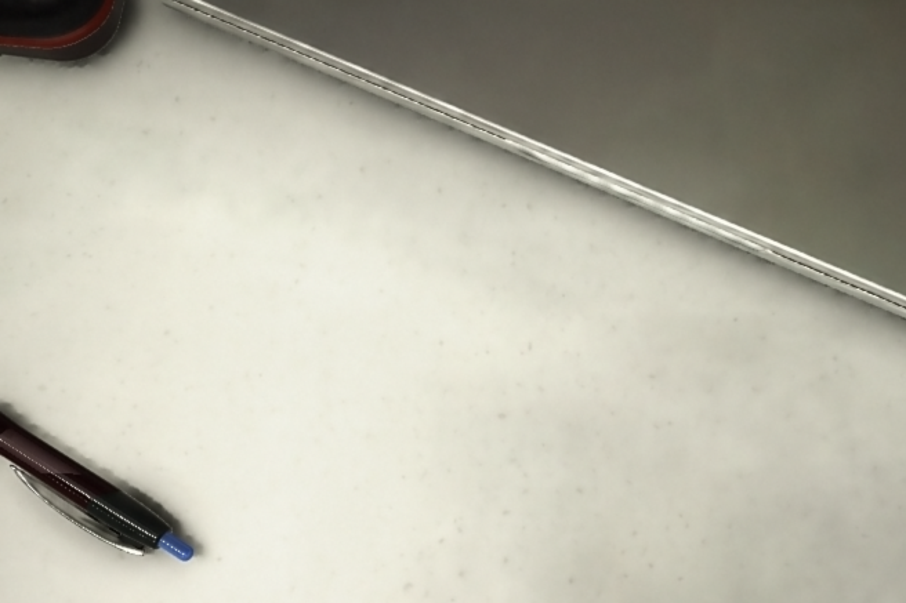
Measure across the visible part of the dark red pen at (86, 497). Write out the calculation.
Actual span ≈ 1.5 cm
Edges: (71, 521), (100, 477)
Apparent span = sqrt((100 - 71)^2 + (521 - 477)^2) = 53 px
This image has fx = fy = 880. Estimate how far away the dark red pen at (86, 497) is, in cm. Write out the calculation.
Distance from the camera = focal length * actual span / apparent span = 880 * 1.5 / 53 = 24.9 cm
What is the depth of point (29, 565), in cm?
26.5
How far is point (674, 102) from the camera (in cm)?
28.7
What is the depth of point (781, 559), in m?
0.274
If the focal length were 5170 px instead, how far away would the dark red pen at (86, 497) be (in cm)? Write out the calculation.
Distance from the camera = focal length * actual span / apparent span = 5170 * 1.5 / 53 = 146.3 cm
